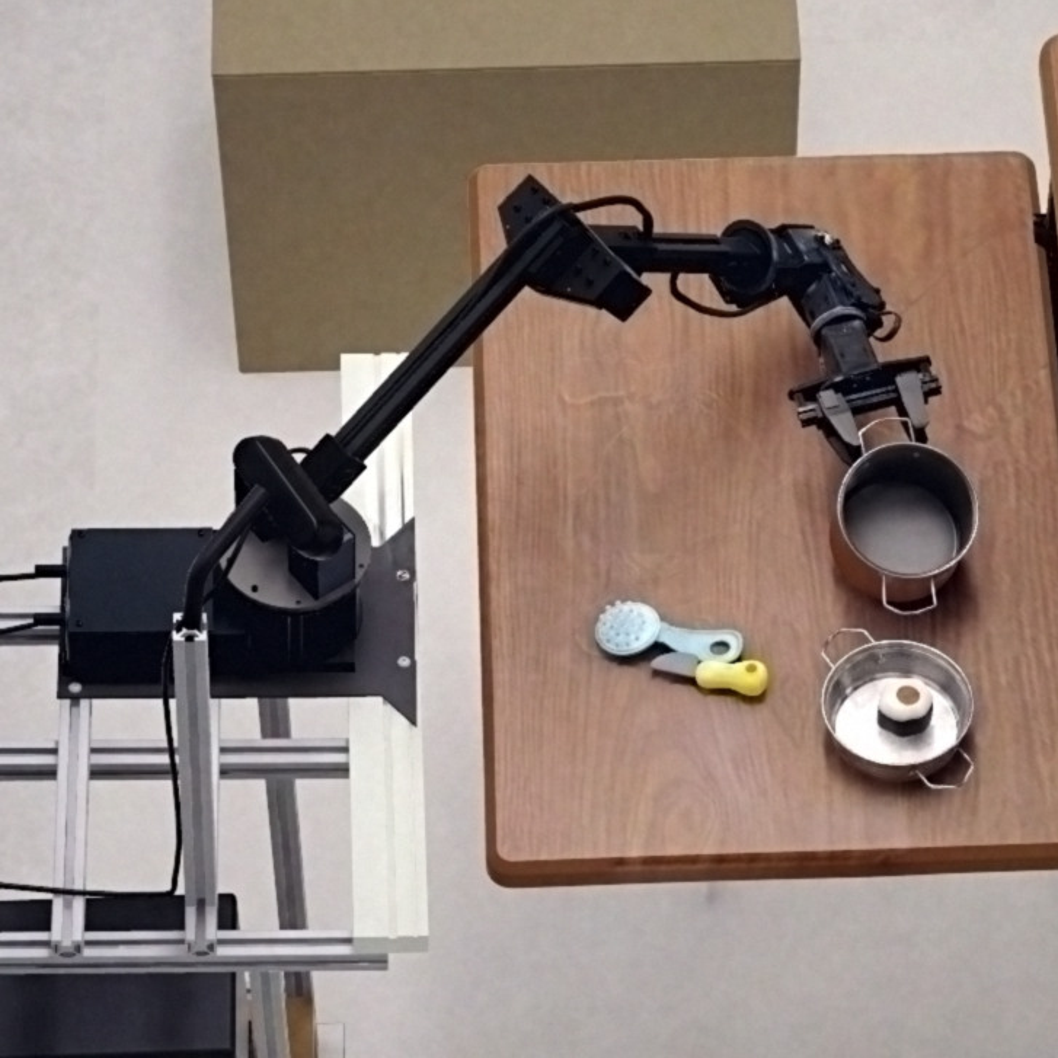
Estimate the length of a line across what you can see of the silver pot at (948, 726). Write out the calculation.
Physical size ~ 10.0 cm
Opposite edges: (822, 708), (973, 708)
Size in the image = 973 - 822 = 151 px
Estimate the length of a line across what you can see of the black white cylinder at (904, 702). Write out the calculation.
Physical size ~ 4.0 cm
Opposite edges: (904, 678), (904, 737)
Size in the image = 737 - 678 = 59 px
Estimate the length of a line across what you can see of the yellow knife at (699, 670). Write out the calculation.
Physical size ~ 8.0 cm
Opposite edges: (650, 665), (766, 679)
Size in the image = sqrt((766 - 650)**2 + (679 - 665)**2) = 117 px
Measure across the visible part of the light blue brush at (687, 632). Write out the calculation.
Physical size ~ 9.9 cm
Opposite edges: (595, 626), (742, 637)
Size in the image = sqrt((742 - 595)**2 + (637 - 626)**2) = 147 px
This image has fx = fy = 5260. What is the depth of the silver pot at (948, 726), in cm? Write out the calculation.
Depth = focal length * physical size / size in the image = 5260 * 10.0 / 151 = 348.3 cm
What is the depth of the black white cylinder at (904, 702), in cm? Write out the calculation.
Depth = focal length * physical size / size in the image = 5260 * 4.0 / 59 = 356.6 cm
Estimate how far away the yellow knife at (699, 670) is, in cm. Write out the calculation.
Depth = focal length * physical size / size in the image = 5260 * 8.0 / 117 = 359.7 cm
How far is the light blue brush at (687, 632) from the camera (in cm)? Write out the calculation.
Depth = focal length * physical size / size in the image = 5260 * 9.9 / 147 = 354.2 cm
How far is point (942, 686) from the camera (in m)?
3.525
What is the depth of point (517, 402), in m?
3.674
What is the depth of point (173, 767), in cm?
325.8
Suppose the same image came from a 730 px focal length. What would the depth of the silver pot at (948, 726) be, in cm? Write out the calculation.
Depth = focal length * physical size / size in the image = 730 * 10.0 / 151 = 48.3 cm
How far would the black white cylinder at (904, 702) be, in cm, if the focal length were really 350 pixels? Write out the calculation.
Depth = focal length * physical size / size in the image = 350 * 4.0 / 59 = 23.7 cm
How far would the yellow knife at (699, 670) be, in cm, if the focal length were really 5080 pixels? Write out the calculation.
Depth = focal length * physical size / size in the image = 5080 * 8.0 / 117 = 347.4 cm
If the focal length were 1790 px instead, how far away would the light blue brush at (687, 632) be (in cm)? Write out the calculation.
Depth = focal length * physical size / size in the image = 1790 * 9.9 / 147 = 120.6 cm
